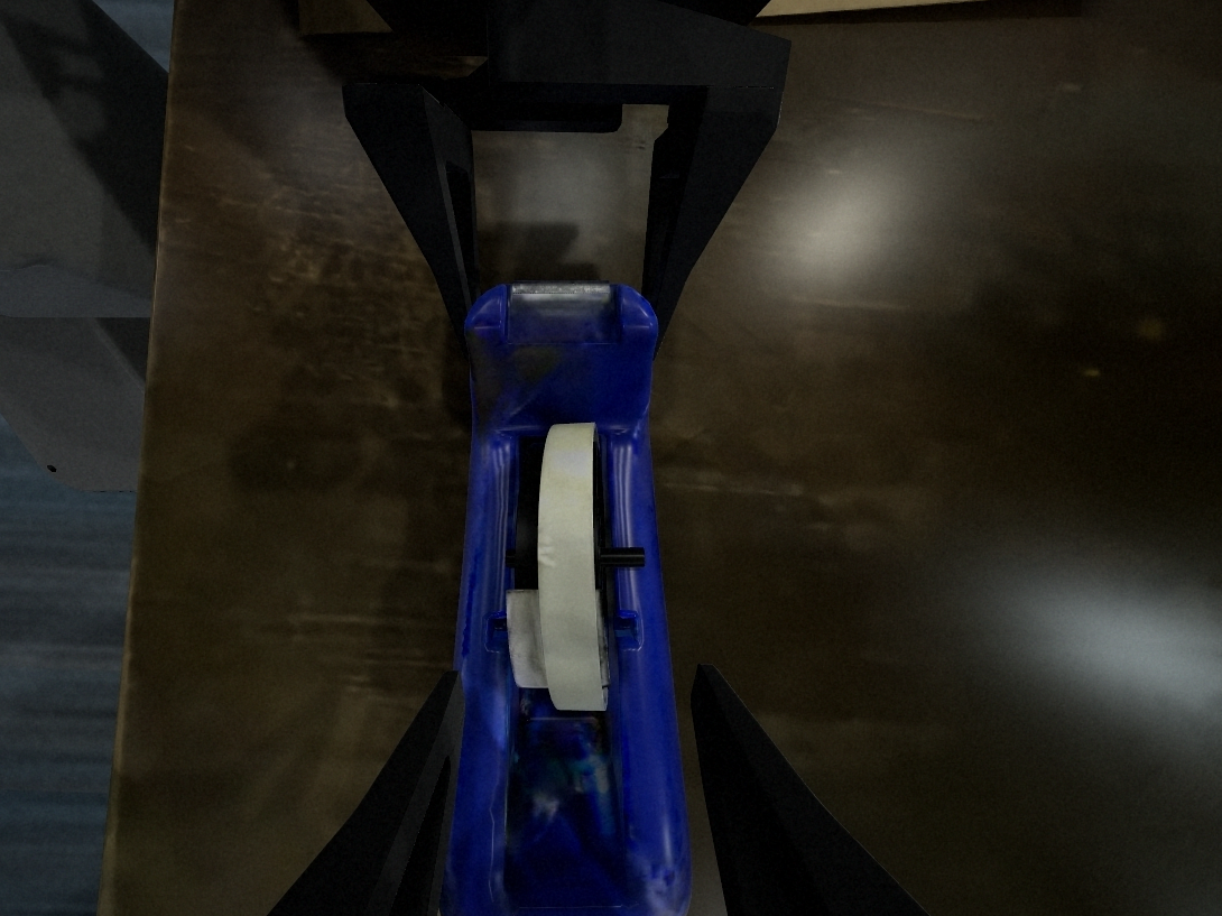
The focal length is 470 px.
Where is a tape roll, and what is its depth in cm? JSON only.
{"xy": [571, 666], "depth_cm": 10.7}
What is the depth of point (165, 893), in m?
0.223
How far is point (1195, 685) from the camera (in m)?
0.230
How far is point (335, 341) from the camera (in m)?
0.224
